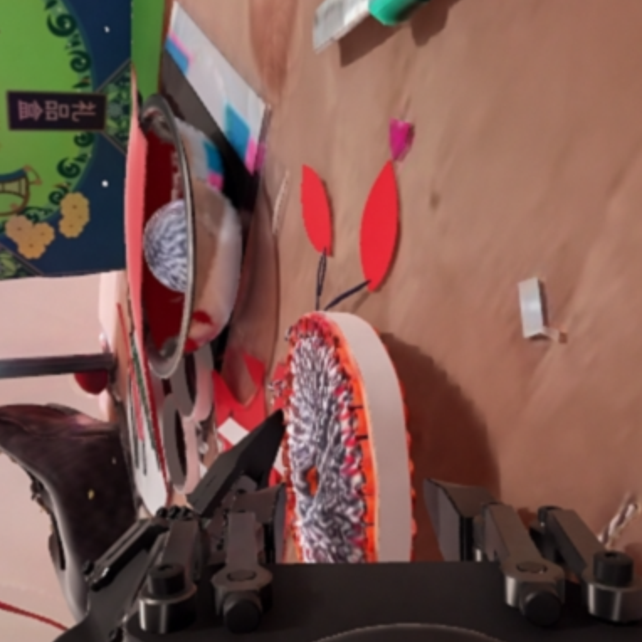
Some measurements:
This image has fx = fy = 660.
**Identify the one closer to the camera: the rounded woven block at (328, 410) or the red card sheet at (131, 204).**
The rounded woven block is nearer.

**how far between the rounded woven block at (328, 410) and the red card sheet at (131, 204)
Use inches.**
approx 10.6 in

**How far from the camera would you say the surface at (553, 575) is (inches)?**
Somewhere near 4.5 in.

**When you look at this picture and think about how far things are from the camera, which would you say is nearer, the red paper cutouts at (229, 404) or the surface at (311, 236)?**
Looks like the surface at (311, 236).

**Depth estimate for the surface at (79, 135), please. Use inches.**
About 24.9 in.

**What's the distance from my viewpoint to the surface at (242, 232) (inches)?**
15.5 in from the camera.

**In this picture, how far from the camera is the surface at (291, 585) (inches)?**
Roughly 5.0 in from the viewpoint.

